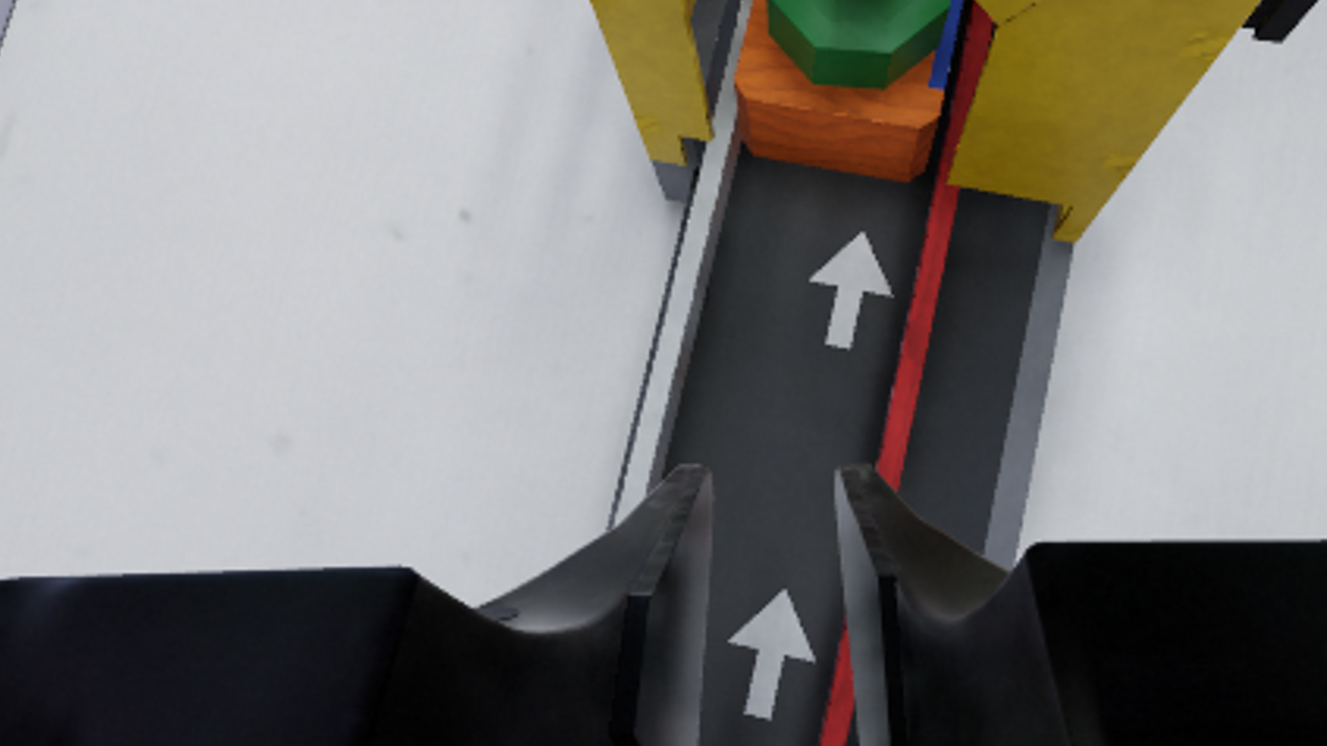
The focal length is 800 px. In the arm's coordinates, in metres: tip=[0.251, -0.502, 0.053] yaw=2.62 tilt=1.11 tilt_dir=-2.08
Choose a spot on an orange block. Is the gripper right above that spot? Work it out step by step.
Orange block: at (879, 117)
Going straight down, the gripper lands at: (789, 513)
Gap right in the image ≈ 0.030 m
Gap up in the image ≈ 0.113 m
Image right, in the arm's axes = (cos(yaw), sin(yaw)) = (cos(2.62), sin(2.62)) = (-0.867, 0.498)
Image up, in the arm's axes = (-sin(yaw), cos(yaw)) = (-0.498, -0.867)
Move = gap right × image right + gap up × image up = 0.030 × (-0.867, 0.498) + 0.113 × (-0.498, -0.867) = (-0.082, -0.083) m
Target = tip + move = (0.251, -0.502) + (-0.082, -0.083) = (0.169, -0.585) m
Distance to move = √((-0.082)² + (-0.083)²) = 0.117 m
Lined up (within 0.02 m)? 0.117 ≥ 0.02, so no
